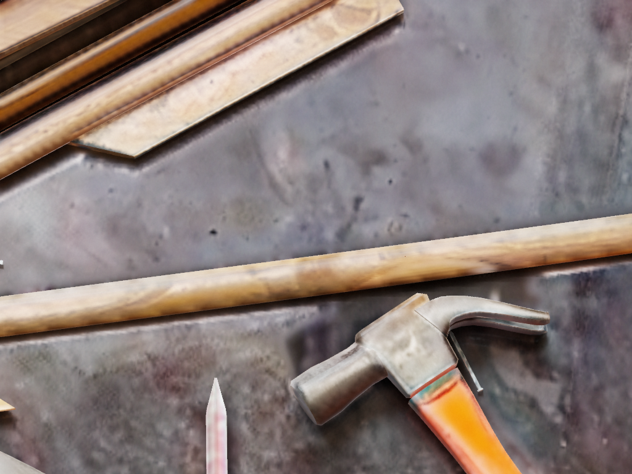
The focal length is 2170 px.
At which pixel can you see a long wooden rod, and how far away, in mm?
(273, 274), 964 mm

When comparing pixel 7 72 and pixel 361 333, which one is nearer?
pixel 361 333

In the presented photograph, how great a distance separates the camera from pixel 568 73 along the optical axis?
3.306 feet

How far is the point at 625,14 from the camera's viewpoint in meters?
1.02

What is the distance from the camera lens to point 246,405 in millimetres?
951

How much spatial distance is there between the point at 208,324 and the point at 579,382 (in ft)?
0.55

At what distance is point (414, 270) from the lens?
96.6 centimetres

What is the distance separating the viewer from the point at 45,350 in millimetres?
957

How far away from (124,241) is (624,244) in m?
0.22

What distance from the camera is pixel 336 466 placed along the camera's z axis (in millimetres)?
944

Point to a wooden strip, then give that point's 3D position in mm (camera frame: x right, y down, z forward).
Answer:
(201,94), at (-52, -65, 994)

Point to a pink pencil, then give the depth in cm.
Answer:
(217, 430), 93.8 cm

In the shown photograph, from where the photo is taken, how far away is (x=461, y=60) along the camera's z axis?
1.01 metres

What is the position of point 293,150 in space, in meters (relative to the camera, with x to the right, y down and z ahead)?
(-0.010, -0.039, 0.991)

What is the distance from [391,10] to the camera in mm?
1010

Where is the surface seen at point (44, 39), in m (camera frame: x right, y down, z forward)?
(-0.125, -0.091, 0.997)

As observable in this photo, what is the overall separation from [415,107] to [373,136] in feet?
0.08

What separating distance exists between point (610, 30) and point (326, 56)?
0.439 ft
